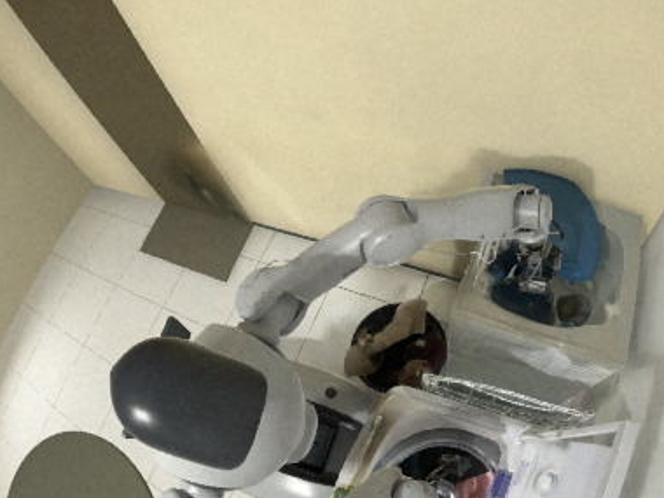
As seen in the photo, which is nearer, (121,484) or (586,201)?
(586,201)

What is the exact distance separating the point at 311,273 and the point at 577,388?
3.616 feet

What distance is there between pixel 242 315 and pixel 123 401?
1.361 ft

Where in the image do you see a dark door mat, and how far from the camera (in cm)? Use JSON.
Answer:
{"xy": [222, 275], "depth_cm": 253.9}

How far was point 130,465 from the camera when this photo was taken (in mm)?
1554

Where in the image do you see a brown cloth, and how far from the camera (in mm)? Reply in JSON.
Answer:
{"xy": [369, 364], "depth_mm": 1614}

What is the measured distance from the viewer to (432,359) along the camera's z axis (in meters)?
1.54

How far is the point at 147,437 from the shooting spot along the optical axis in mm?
459

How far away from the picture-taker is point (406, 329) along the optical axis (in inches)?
63.83

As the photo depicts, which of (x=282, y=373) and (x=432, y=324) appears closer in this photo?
(x=282, y=373)

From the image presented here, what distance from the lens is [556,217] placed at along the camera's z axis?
1163 mm

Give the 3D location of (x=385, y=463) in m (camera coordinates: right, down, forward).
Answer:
(0.151, 0.601, 1.141)

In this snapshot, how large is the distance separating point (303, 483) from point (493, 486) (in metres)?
0.83

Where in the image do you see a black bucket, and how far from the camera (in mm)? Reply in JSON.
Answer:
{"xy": [371, 320], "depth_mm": 1757}

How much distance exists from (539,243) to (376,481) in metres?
0.60

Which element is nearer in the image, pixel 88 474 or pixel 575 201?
pixel 575 201

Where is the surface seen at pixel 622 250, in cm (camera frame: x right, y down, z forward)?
(89.3, -0.7, 116.7)

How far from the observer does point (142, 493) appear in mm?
1482

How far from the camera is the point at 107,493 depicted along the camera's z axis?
59.28 inches

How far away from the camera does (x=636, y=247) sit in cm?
115.6
